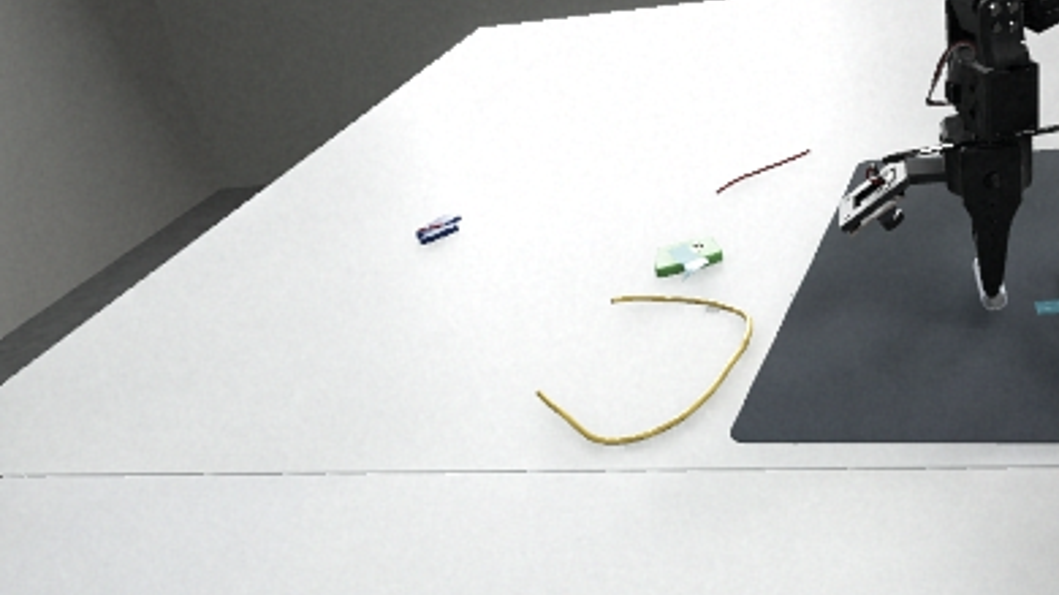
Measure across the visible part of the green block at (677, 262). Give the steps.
Physical span ≈ 5.0 cm
Endpoints: (654, 269), (721, 250)
Apparent span = √((721 - 654)² + (269 - 250)²) = 70 px
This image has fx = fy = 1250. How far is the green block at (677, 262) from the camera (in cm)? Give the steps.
Depth = focal length × physical span / apparent span = 1250 × 5.0 / 70 = 89.3 cm
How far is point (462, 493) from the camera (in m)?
0.672
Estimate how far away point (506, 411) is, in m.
0.745
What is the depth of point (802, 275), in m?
0.848
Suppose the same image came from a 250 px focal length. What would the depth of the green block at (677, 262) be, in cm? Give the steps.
Depth = focal length × physical span / apparent span = 250 × 5.0 / 70 = 17.9 cm
